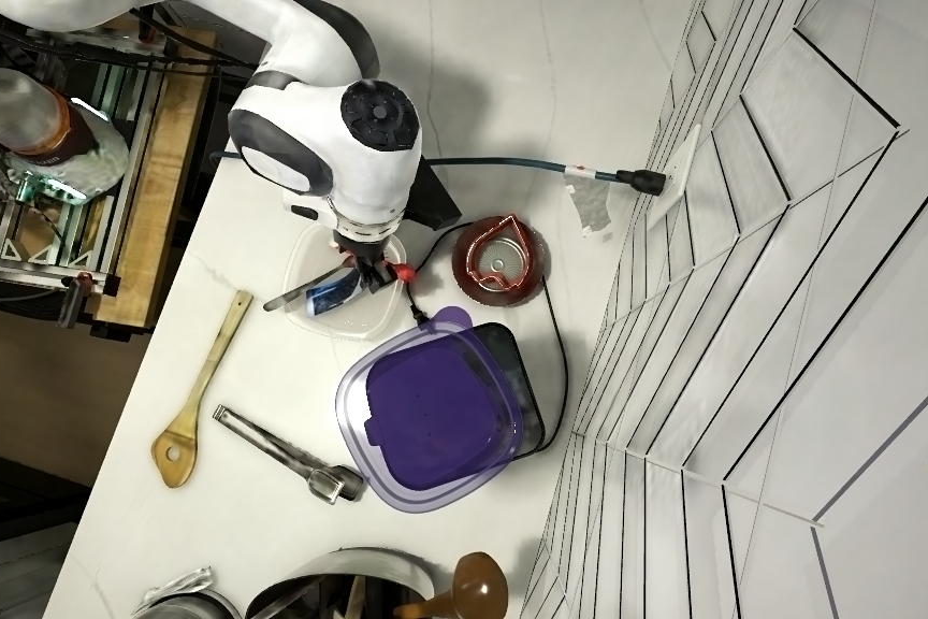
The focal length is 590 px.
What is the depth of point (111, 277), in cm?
107.3
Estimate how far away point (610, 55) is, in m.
0.92
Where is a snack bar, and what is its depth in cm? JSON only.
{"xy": [342, 296], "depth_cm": 86.0}
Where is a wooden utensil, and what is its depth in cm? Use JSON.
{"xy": [180, 473], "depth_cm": 84.3}
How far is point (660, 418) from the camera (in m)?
0.43
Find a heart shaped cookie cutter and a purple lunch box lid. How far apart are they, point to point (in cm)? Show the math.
Heart shaped cookie cutter: at (526, 271), depth ≈ 82.1 cm
Purple lunch box lid: at (432, 430), depth ≈ 58.9 cm
Offset in the image plane ≈ 21.1 cm
Depth offset = 82.1 - 58.9 = 23.2 cm
Distance = sqrt(offset in the image plane^2 + depth offset^2) = sqrt(21.1^2 + 23.2^2) = 31.4 cm
